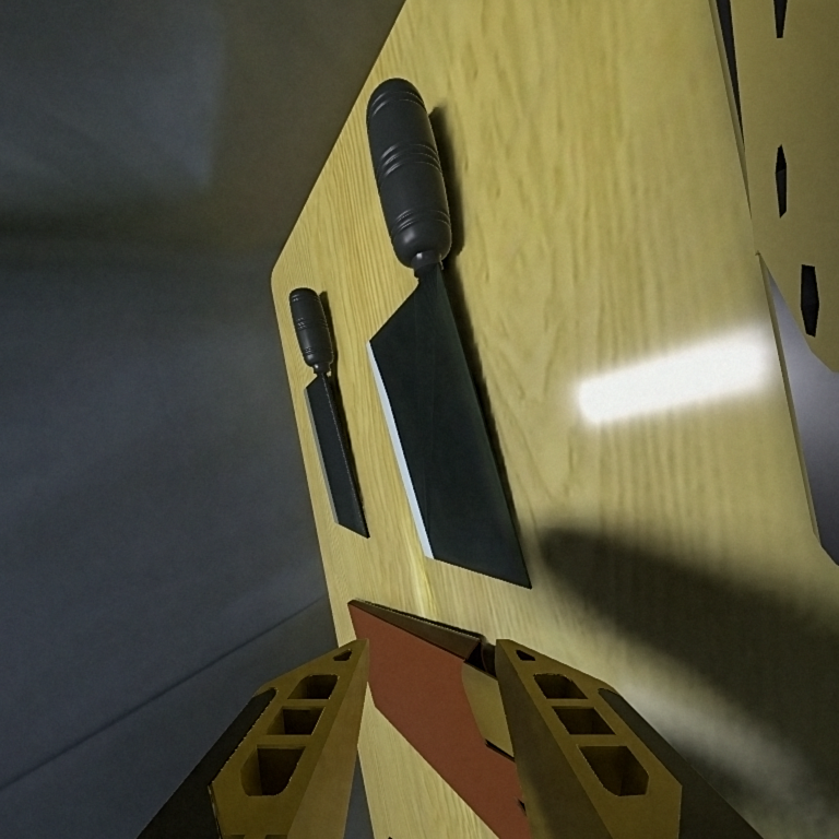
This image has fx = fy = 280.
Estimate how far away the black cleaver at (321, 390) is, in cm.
30.6
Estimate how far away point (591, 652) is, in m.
0.143
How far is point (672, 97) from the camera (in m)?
0.097
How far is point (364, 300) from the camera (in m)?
0.249
